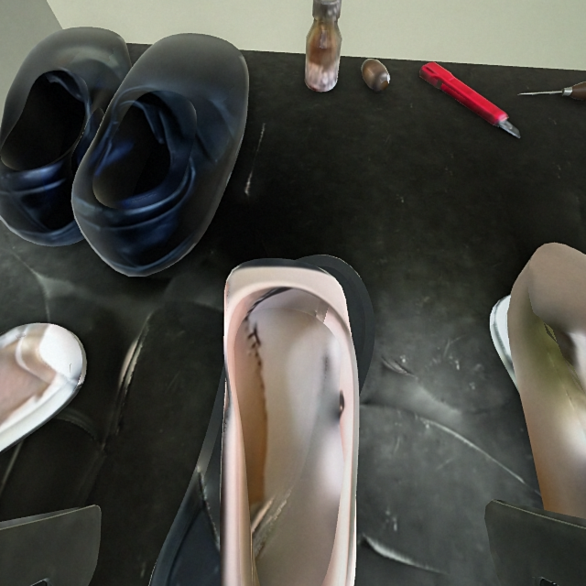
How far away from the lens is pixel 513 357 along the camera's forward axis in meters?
0.21

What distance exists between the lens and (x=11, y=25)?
0.55 m

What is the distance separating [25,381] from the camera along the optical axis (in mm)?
211

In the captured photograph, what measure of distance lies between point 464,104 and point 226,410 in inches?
15.28

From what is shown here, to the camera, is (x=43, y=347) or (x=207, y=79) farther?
(x=207, y=79)

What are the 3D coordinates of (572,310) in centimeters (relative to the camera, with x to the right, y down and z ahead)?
(17.2, 1.1, 18.9)

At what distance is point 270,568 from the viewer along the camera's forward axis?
0.15 m

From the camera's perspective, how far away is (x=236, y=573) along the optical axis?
115mm

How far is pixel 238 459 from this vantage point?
140 millimetres

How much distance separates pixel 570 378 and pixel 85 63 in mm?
435

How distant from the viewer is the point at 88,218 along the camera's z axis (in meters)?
0.21

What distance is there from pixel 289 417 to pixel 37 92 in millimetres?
338

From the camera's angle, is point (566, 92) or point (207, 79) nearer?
point (207, 79)

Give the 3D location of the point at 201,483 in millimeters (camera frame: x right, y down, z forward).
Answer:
(-52, 108, 174)

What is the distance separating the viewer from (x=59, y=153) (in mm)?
285

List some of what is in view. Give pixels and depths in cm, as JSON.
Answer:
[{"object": "small bottle", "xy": [318, 37], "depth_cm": 30.2}, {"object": "red utility knife", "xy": [465, 98], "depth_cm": 33.1}, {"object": "pale pink slipper", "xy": [313, 376], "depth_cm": 19.5}, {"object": "dark shoes", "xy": [130, 164], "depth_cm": 25.9}]

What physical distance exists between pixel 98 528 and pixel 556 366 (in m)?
0.22

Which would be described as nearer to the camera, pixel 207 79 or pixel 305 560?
pixel 305 560
